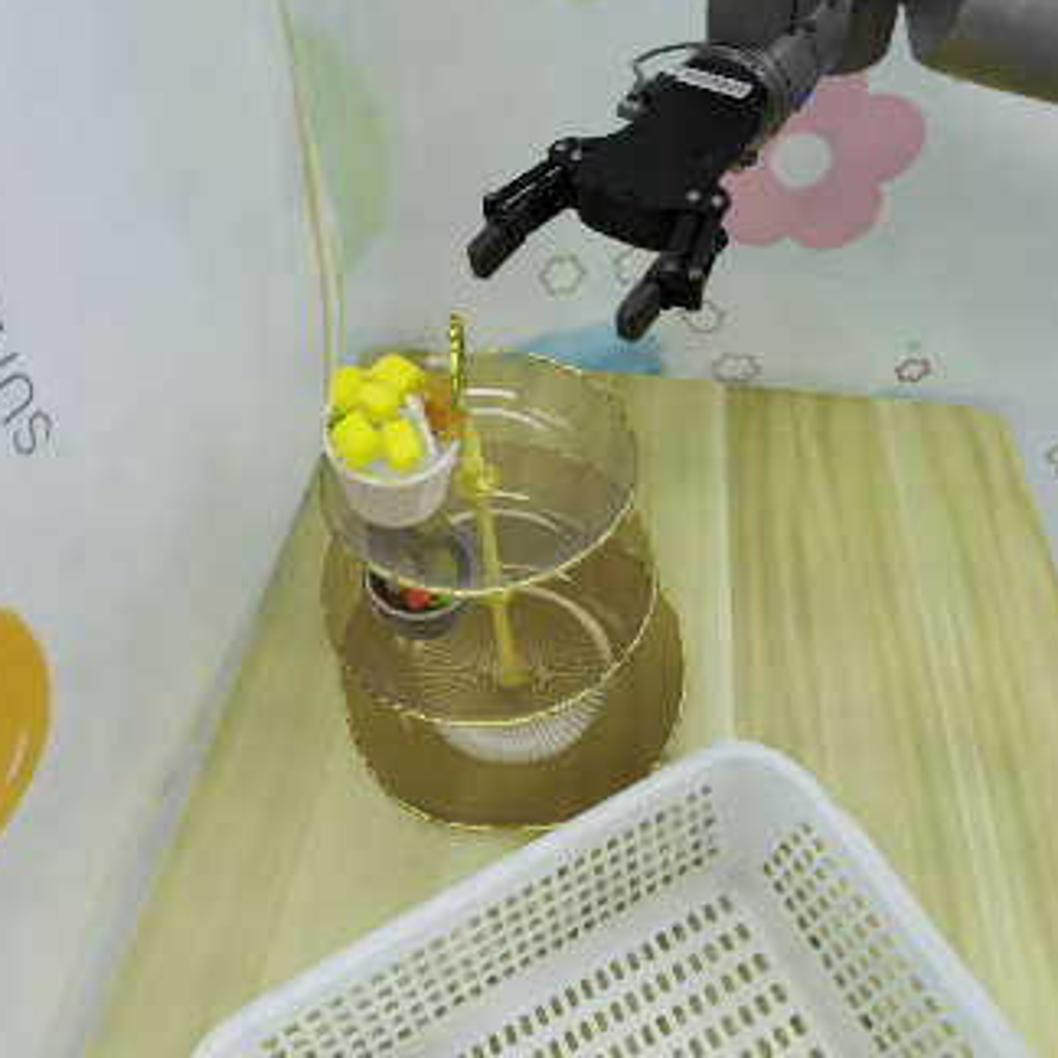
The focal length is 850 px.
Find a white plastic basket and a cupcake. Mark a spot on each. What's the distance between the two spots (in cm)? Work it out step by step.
White plastic basket: at (742, 808), depth ≈ 47.2 cm
Cupcake: at (396, 462), depth ≈ 37.0 cm
Gap in the image plane ≈ 26.9 cm
Depth gap = 47.2 − 37.0 = 10.2 cm
Distance = √(gap in the image plane² + depth gap²) = √(26.9² + 10.2²) = 28.8 cm
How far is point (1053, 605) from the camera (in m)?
0.628
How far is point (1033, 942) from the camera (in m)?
0.480
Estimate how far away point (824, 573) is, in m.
0.652
